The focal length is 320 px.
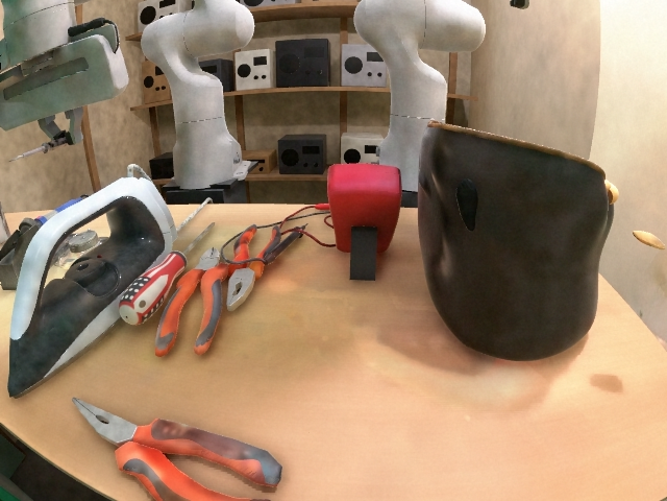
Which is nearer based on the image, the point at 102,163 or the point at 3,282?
the point at 3,282

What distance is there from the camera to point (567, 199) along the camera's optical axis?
0.543 feet

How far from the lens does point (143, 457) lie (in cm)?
14.3

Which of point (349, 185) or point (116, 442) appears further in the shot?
point (349, 185)

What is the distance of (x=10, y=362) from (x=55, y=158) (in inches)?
51.68

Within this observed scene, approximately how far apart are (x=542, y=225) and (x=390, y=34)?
47.4cm

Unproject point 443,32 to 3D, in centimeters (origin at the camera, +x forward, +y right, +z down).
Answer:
(46.5, 19.7, -39.0)

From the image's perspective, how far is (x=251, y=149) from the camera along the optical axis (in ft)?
5.95

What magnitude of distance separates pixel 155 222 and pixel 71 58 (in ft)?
0.70

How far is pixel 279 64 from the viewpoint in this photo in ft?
4.53

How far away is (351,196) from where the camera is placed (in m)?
0.29

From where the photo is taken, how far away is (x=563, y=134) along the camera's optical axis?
2.046ft

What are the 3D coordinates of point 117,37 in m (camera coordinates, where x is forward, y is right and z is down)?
(0.223, -0.218, -0.215)

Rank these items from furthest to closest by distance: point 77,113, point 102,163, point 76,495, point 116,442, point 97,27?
point 102,163 → point 76,495 → point 77,113 → point 97,27 → point 116,442

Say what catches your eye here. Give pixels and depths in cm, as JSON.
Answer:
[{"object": "orange long nose pliers", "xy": [146, 453], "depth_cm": 14.6}, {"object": "orange side cutters", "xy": [169, 316], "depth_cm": 26.0}, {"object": "red multimeter", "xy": [370, 206], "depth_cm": 29.8}]

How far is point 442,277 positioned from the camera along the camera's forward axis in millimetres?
247

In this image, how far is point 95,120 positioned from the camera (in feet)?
3.89

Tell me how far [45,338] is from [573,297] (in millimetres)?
431
